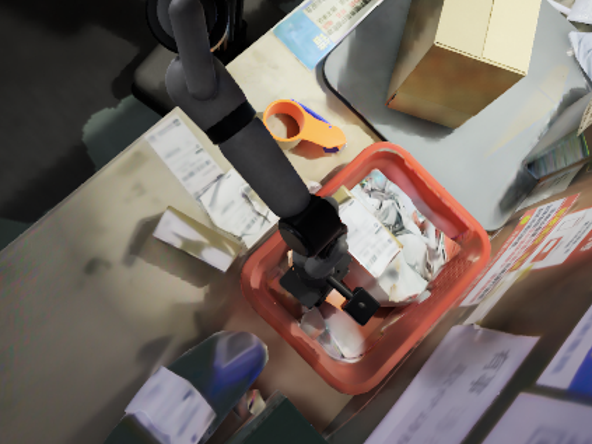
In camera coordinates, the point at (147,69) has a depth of 1.61 m.
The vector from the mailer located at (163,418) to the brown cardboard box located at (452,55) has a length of 0.70 m.
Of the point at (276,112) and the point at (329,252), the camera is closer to the point at (329,252).
